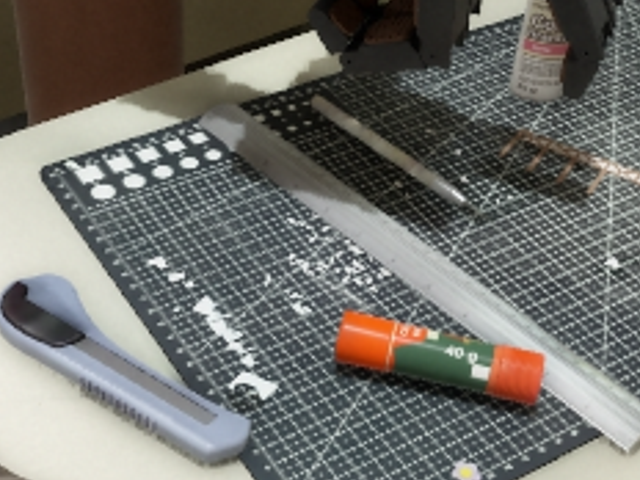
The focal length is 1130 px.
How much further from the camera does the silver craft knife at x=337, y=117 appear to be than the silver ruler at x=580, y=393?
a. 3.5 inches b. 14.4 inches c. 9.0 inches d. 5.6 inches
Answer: d
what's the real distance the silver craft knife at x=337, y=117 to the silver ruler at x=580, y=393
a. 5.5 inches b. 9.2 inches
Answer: b
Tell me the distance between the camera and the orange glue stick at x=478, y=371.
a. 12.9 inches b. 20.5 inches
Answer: b
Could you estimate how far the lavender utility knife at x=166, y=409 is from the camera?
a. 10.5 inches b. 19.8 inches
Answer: b
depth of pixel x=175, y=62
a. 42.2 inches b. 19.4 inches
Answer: a
